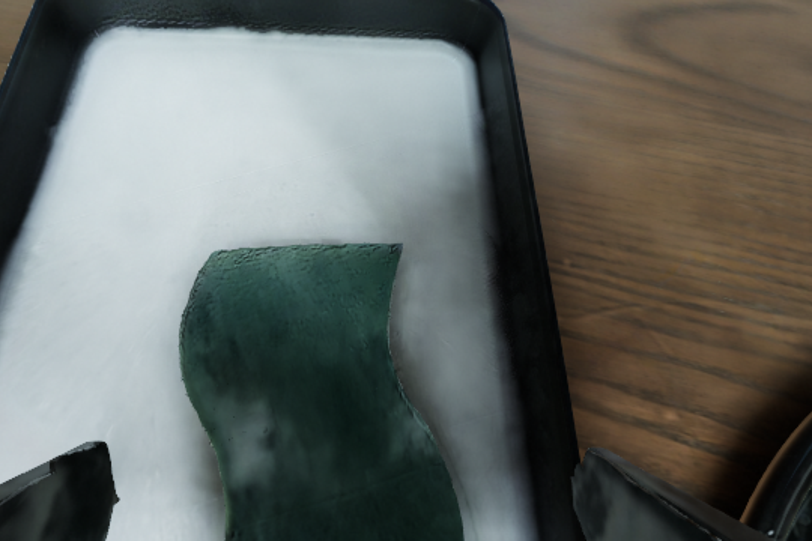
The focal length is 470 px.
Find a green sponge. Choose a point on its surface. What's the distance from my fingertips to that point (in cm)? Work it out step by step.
Where the fingertips would meet: at (350, 469), depth ≈ 9.3 cm
Green sponge: at (375, 460), depth ≈ 13.0 cm
Forward = object depth - fingertip depth = 13.0 - 9.3 = 3.7 cm
Right of the fingertips ≈ 0.6 cm
Down from the fingertips ≈ 1.3 cm
Straight-line distance = √(forward² + right² + down²) = √(3.7² + 0.6² + 1.3²) = 4.0 cm
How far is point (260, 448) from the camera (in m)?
0.13
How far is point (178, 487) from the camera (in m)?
0.14
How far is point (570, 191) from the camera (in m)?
0.21
